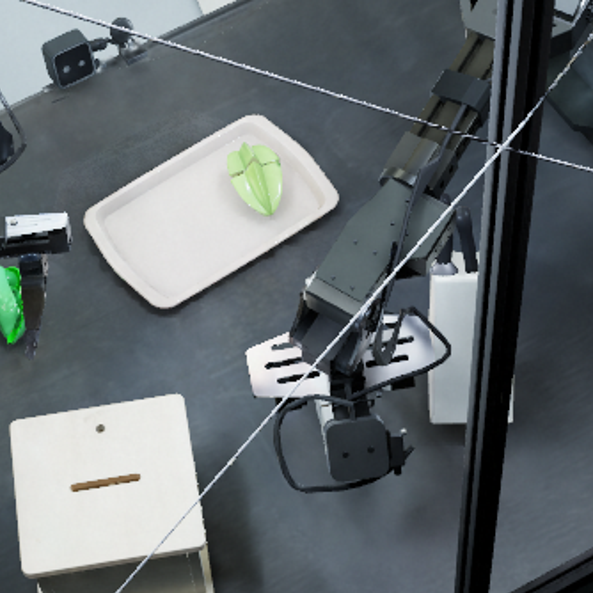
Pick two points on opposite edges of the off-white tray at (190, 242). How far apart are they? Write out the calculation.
Physical size ≈ 22.7 cm
Edge pixels: (113, 268), (306, 152)
Size in pixels = sqrt((306 - 113)^2 + (268 - 152)^2) = 225 px
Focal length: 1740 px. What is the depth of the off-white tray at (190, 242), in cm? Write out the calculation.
Distance = focal length * physical size / size in pixels = 1740 * 22.7 / 225 = 175.5 cm
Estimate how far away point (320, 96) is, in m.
1.76
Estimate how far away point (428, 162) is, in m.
1.31
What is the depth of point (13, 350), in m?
1.65
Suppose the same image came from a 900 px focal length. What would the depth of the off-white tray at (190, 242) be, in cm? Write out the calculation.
Distance = focal length * physical size / size in pixels = 900 * 22.7 / 225 = 90.8 cm
